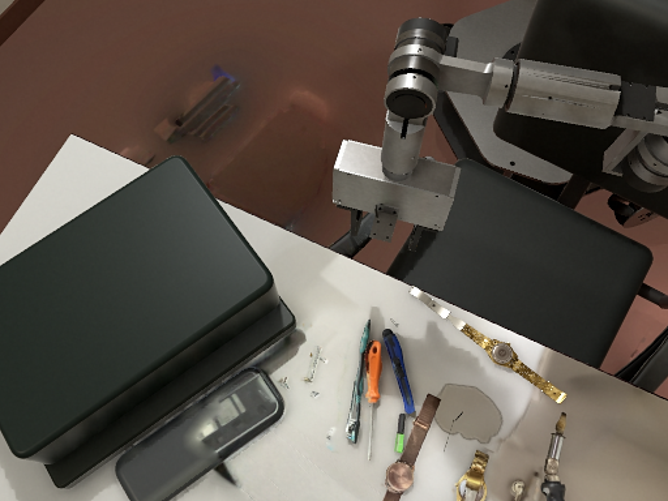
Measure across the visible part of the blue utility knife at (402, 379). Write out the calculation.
True size ~ 13.6 cm
Edges: (387, 329), (415, 418)
Apparent size = sqrt((415 - 387)**2 + (418 - 329)**2) = 93 px
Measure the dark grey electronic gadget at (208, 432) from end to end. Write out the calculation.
True size ~ 25.7 cm
Edges: (125, 492), (273, 386)
Apparent size = sqrt((273 - 125)**2 + (492 - 386)**2) = 182 px
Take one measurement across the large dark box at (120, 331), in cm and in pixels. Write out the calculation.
True size ~ 32.2 cm
Edges: (53, 230), (175, 413)
Apparent size = sqrt((175 - 53)**2 + (413 - 230)**2) = 220 px
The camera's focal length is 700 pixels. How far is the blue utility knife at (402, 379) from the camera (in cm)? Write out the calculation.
Distance from the camera = focal length * true size / apparent size = 700 * 13.6 / 93 = 102.4 cm
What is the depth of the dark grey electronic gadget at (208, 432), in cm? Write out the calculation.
Distance from the camera = focal length * true size / apparent size = 700 * 25.7 / 182 = 98.8 cm
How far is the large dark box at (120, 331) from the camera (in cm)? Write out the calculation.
Distance from the camera = focal length * true size / apparent size = 700 * 32.2 / 220 = 102.5 cm
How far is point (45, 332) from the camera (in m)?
0.982
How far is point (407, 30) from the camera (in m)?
0.710
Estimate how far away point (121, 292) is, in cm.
99.4
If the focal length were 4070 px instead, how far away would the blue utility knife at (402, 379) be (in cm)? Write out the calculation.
Distance from the camera = focal length * true size / apparent size = 4070 * 13.6 / 93 = 595.2 cm
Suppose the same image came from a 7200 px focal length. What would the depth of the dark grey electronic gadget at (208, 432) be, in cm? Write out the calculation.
Distance from the camera = focal length * true size / apparent size = 7200 * 25.7 / 182 = 1016.7 cm
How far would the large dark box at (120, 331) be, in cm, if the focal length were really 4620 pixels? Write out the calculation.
Distance from the camera = focal length * true size / apparent size = 4620 * 32.2 / 220 = 676.2 cm
